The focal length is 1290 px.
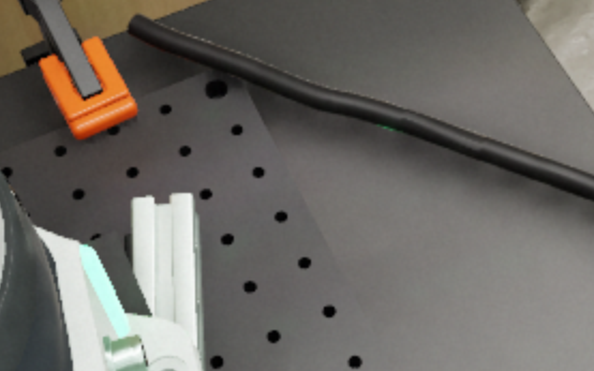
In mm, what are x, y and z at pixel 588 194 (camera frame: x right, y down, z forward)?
(127, 4, 554)

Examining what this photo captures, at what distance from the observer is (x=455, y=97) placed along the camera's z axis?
611mm

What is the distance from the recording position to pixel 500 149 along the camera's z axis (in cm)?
56.5

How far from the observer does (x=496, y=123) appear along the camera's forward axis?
60.2cm

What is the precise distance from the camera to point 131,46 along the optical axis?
2.096 ft

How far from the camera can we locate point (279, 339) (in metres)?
0.538

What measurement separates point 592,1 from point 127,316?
1287mm

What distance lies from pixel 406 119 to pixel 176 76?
12.1cm

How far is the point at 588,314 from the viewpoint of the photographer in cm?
54.8

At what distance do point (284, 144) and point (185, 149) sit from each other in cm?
4.6

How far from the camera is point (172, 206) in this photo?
54.5 centimetres

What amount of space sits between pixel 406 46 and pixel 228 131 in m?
0.102

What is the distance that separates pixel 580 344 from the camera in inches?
21.32

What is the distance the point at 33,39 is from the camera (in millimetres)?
1013

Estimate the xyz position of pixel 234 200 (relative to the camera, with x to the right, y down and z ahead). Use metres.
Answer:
(-0.027, 0.007, 0.574)

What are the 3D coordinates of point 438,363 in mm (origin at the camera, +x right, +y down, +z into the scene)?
(59, 75, 542)
